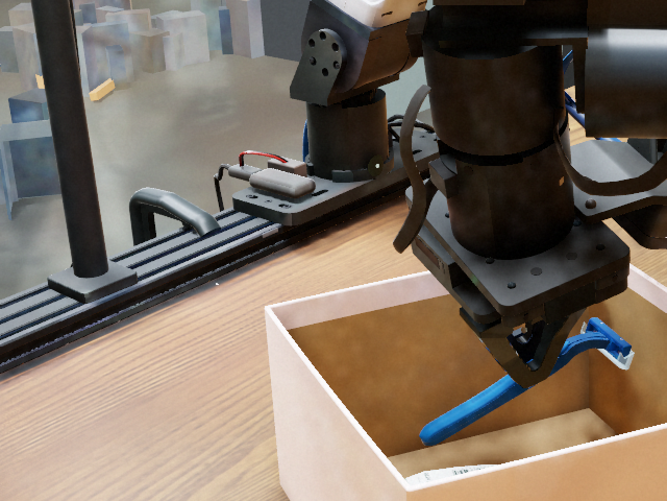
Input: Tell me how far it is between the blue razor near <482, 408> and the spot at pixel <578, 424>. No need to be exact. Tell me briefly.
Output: Best guess: 4 inches.
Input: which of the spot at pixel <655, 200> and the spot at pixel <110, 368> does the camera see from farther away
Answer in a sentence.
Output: The spot at pixel <110, 368> is the more distant one.
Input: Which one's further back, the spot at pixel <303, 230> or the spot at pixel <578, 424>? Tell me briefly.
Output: Looks like the spot at pixel <303, 230>.
